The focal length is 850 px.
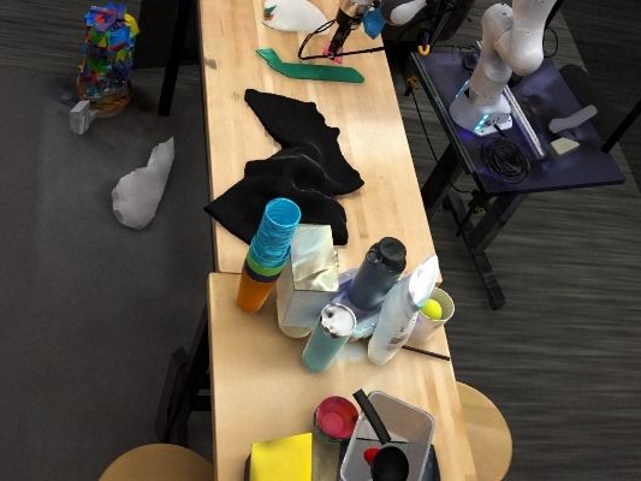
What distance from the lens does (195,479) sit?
206.3cm

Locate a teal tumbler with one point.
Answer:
[328, 325]

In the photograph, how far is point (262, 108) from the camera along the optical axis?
241.4cm

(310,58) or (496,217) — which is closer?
(310,58)

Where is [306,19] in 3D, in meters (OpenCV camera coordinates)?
(-0.046, -0.705, 2.703)

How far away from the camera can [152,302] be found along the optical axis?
312.4 cm

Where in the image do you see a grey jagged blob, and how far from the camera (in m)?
(147,185), 3.350 m

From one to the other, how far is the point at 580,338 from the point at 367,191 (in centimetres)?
168.6

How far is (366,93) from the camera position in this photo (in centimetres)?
259.2

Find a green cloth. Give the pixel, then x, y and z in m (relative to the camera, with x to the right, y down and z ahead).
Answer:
(271, 55), at (-0.149, -0.558, 2.555)

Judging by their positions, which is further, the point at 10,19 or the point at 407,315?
the point at 10,19

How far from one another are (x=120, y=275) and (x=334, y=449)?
1.536 meters

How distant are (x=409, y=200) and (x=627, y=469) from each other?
1634 mm

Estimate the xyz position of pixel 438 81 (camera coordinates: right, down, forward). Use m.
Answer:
(0.399, -0.540, 2.876)

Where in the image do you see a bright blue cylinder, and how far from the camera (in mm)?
(285, 215), 1820 mm

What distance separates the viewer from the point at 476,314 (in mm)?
3533

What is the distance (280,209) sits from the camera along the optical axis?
1810 mm

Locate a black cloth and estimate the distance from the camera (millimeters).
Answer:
(241, 208), 2171 millimeters

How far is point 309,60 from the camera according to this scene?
2606mm

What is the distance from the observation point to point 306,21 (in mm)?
2701

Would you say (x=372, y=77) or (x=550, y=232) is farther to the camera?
(x=550, y=232)

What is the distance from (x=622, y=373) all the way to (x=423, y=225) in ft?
5.505
